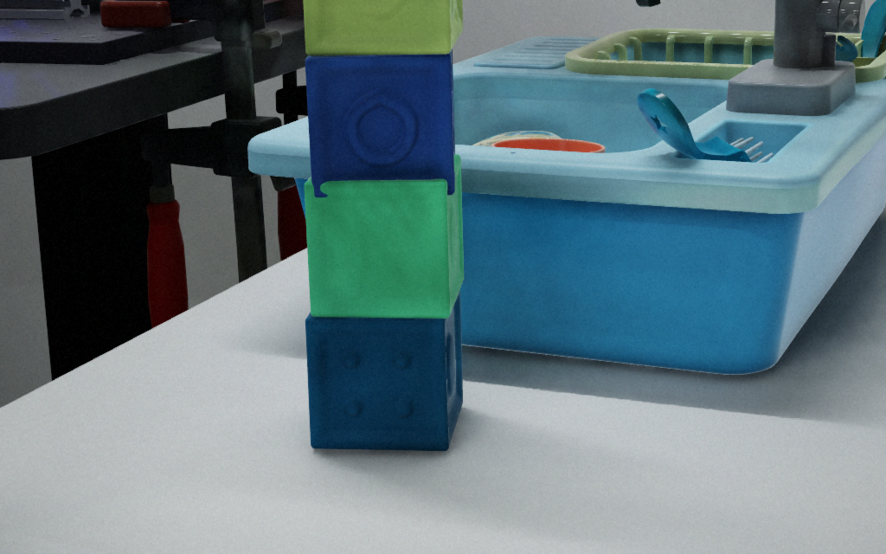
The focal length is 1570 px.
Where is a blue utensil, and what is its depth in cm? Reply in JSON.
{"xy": [676, 137], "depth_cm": 65.0}
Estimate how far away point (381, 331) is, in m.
0.599
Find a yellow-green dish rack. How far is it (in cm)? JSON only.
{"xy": [608, 67], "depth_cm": 88.3}
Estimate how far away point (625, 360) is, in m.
0.699
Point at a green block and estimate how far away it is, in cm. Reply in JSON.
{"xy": [415, 269], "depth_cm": 59.2}
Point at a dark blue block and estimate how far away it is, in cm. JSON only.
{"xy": [374, 391], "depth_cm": 60.7}
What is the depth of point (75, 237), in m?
1.079
